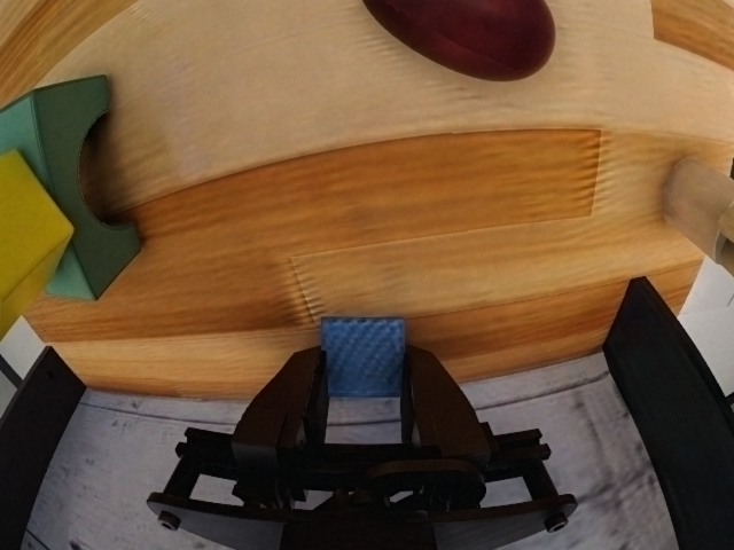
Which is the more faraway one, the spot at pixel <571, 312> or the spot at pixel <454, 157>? The spot at pixel <571, 312>.
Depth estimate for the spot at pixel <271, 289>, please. 10.3 centimetres.
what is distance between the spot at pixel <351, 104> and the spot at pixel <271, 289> 6.3 centimetres.
